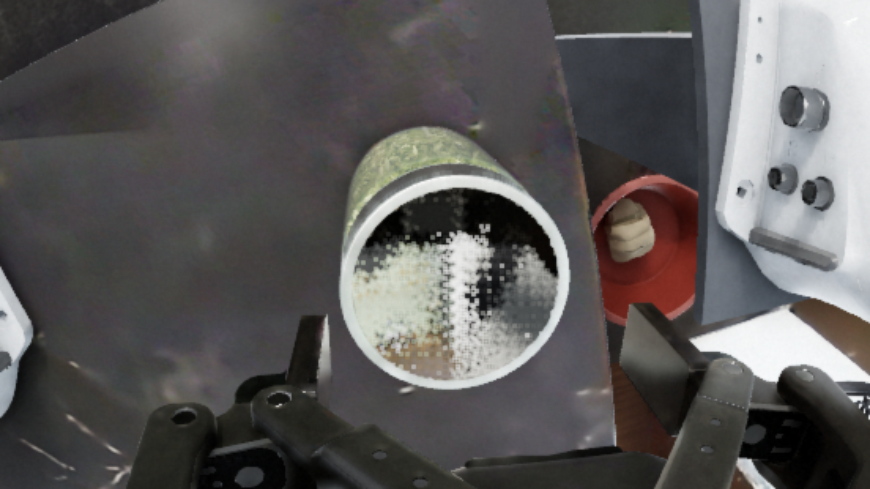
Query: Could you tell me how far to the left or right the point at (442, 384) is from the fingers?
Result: Left 6 mm.
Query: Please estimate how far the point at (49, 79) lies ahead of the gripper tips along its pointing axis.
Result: Approximately 136 mm.
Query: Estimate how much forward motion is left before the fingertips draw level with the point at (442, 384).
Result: Approximately 21 mm.
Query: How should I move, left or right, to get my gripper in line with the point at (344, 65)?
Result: Left.
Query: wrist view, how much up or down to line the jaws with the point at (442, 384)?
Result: Down 36 mm.
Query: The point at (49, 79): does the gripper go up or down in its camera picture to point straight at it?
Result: Up.
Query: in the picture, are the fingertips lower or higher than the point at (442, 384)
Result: Higher.
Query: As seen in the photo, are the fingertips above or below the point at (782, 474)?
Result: Above.
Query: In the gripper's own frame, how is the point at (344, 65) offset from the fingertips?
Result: Left 43 mm; up 70 mm; forward 137 mm.
